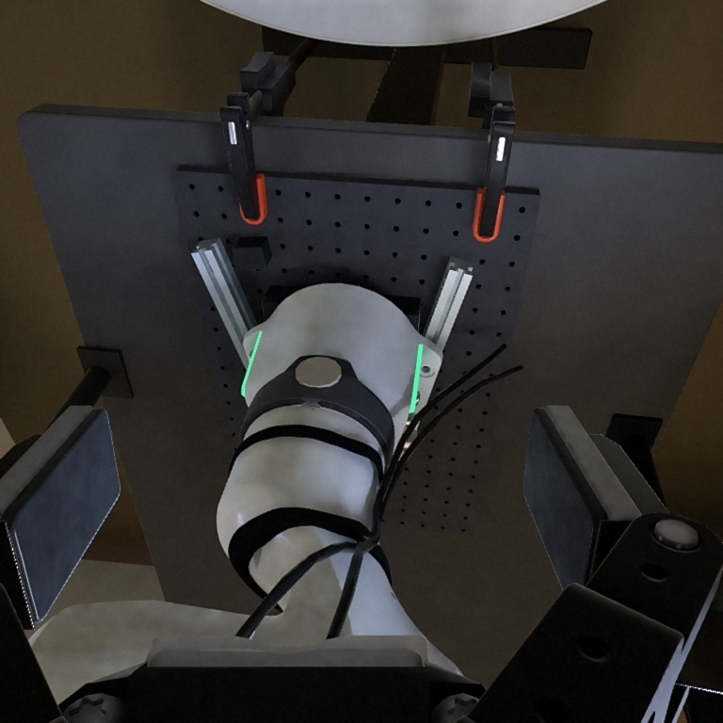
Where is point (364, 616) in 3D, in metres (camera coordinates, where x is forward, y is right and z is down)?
(0.332, 0.002, 0.135)

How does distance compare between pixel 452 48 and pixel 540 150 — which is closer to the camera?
pixel 540 150

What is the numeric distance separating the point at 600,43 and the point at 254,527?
1.20 metres

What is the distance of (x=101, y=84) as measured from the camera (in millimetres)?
1371

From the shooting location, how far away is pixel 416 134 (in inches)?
19.76

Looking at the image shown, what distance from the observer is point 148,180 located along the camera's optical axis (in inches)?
22.03

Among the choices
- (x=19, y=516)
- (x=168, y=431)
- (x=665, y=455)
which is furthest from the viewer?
(x=665, y=455)

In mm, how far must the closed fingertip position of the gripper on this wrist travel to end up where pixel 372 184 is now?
409

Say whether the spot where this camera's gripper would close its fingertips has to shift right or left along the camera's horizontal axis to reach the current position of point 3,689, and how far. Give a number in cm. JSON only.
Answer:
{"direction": "left", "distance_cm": 2.4}

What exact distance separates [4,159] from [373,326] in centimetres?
139.6

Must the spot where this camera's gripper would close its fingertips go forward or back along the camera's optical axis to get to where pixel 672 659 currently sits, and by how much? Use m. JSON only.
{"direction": "back", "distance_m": 0.081}

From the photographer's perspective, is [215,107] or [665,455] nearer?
[215,107]

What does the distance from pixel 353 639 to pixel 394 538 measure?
79.5 centimetres

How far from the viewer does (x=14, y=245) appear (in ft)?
5.48

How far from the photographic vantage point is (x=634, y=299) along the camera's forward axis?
0.56m

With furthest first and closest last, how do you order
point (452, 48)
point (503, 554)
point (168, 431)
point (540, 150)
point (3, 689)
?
1. point (452, 48)
2. point (503, 554)
3. point (168, 431)
4. point (540, 150)
5. point (3, 689)

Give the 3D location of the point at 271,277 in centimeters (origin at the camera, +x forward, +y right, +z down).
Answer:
(59.0, -8.5, -7.9)

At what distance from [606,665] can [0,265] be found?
6.440 feet

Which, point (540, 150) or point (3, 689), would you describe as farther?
point (540, 150)

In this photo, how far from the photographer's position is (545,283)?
567mm

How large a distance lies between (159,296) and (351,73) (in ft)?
2.81

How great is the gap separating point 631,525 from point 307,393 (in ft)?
1.22

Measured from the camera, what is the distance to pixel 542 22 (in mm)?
551

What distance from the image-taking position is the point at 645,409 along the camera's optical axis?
2.105ft

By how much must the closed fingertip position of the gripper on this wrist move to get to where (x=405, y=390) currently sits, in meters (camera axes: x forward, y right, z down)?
(0.373, 0.044, 0.011)

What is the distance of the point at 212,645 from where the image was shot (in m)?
0.07

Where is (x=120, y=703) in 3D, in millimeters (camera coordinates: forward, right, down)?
(65, -25, 35)
